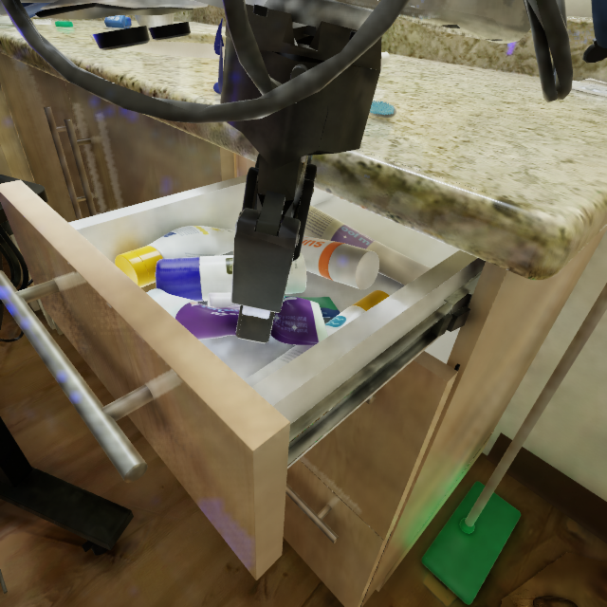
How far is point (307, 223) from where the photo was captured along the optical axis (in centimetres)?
40.3

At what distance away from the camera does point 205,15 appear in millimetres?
1118

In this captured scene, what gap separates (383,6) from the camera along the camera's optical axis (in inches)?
3.51

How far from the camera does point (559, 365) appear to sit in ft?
2.195

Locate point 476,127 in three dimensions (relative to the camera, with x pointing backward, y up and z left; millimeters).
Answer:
(-359, 154, -152)

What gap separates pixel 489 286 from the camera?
30.1 centimetres

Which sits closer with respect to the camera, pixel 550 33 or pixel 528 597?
pixel 550 33

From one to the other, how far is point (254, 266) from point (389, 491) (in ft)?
1.232

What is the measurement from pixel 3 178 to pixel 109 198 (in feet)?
0.749

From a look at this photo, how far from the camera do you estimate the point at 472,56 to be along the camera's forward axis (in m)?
0.696

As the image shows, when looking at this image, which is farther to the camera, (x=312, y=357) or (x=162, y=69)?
(x=162, y=69)

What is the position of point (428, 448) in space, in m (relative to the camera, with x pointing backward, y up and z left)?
(-0.419, -0.148, -0.127)

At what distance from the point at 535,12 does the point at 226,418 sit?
0.161 m

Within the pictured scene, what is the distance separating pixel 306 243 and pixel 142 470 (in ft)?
0.770

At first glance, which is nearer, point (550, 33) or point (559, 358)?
point (550, 33)

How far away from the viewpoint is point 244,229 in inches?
6.79

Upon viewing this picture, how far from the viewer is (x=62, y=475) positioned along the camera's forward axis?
949mm

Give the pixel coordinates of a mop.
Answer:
[463, 569]
